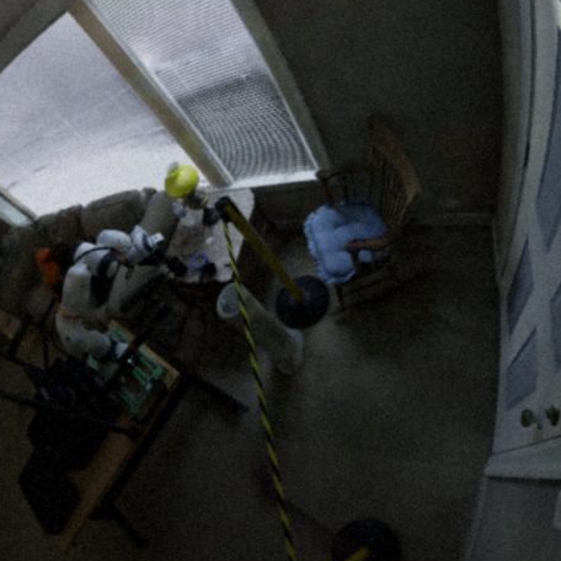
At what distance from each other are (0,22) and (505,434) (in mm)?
3205

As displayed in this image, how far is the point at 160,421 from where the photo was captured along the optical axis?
1972mm

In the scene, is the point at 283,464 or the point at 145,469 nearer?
the point at 283,464

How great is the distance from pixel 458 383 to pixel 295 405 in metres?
0.903

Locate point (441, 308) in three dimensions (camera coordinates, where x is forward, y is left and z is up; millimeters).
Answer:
(1960, -913, -154)

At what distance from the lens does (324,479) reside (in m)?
1.739

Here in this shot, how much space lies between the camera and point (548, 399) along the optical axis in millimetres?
795

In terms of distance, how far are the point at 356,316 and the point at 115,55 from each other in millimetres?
1957

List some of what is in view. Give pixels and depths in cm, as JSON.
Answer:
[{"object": "blue chair cushion", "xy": [363, 220], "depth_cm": 190.7}, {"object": "yellow table lamp", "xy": [185, 175], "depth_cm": 183.9}, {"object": "wooden chair", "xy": [394, 151], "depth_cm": 152.9}, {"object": "yellow pole", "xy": [300, 298], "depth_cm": 222.6}]

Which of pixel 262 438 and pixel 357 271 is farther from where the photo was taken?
pixel 262 438

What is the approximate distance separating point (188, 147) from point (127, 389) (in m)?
1.416

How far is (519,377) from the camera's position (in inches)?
46.60

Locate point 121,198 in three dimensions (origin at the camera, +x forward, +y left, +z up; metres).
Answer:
(2.095, 0.978, 0.512)

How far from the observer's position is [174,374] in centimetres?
154.8

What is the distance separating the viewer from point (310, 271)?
95.00 inches

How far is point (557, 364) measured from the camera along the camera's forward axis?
76.7 centimetres

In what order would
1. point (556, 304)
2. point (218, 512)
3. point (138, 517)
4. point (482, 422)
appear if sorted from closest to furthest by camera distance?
point (556, 304)
point (482, 422)
point (218, 512)
point (138, 517)

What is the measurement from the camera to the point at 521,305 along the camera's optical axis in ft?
4.186
